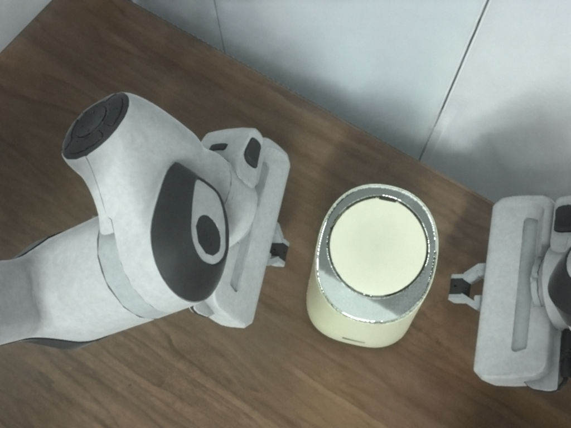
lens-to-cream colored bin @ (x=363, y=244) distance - 25 inches
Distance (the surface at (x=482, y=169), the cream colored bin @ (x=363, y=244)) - 15 inches
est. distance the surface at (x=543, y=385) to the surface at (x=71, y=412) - 21 inches
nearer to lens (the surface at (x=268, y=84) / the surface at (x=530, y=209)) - the surface at (x=530, y=209)
